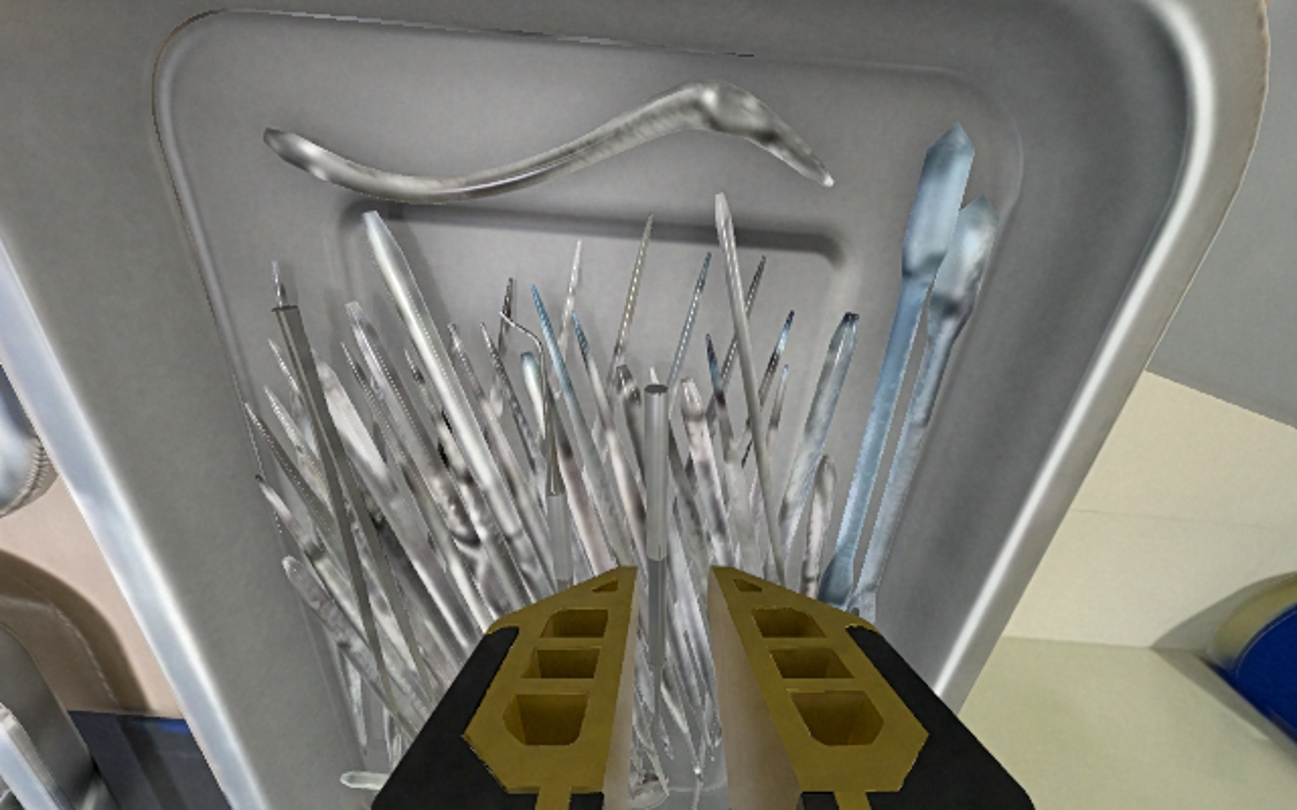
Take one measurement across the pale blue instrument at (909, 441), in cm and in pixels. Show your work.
Physical span ≈ 11.5 cm
Opposite edges: (859, 611), (984, 193)
Span in pixels = √((984 − 859)² + (611 − 193)²) = 436 px
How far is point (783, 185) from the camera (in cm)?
10.3
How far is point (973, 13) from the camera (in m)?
0.078
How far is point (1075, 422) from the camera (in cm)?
9.8
